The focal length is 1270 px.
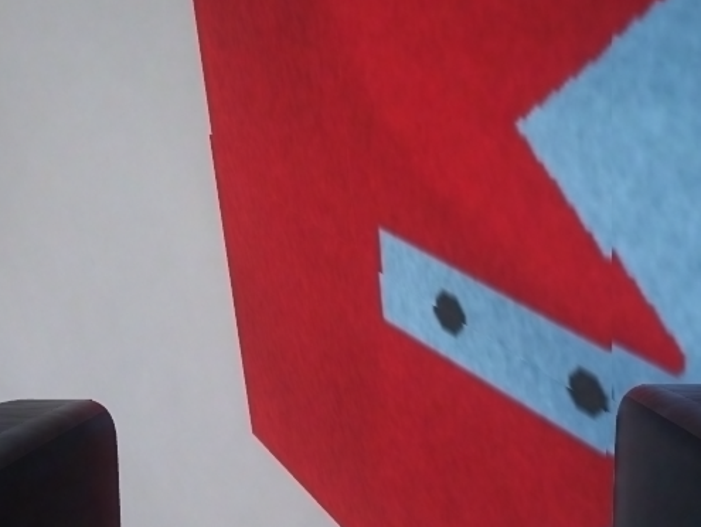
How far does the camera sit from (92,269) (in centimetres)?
47.9

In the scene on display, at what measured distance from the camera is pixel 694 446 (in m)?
0.06

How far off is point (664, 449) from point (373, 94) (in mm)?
169

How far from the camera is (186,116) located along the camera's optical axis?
361 mm

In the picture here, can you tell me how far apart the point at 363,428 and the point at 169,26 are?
13.5 centimetres

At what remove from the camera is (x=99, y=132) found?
0.42 meters

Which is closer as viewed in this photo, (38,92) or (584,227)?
(584,227)

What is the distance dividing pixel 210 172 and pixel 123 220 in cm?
8.3

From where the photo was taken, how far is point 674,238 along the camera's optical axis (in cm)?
17.6

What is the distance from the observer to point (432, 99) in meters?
0.21

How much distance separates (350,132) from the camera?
24.2 cm

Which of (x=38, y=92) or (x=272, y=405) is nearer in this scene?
(x=272, y=405)

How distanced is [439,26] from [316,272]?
0.08 m

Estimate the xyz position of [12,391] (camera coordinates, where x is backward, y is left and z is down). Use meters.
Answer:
(-0.658, 0.173, 0.065)

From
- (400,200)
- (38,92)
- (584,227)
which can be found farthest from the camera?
(38,92)

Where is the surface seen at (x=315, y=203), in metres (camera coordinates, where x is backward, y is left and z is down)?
(-0.267, 0.007, -0.013)

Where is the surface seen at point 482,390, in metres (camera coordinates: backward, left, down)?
(-0.232, -0.024, 0.023)

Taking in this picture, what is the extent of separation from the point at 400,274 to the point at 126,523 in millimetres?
346

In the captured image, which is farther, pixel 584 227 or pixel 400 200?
pixel 400 200

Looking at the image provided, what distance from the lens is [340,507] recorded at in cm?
30.5

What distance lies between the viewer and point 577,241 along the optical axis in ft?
0.64

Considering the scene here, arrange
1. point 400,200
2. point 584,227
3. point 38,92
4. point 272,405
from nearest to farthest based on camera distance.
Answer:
1. point 584,227
2. point 400,200
3. point 272,405
4. point 38,92

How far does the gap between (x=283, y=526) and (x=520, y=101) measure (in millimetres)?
235
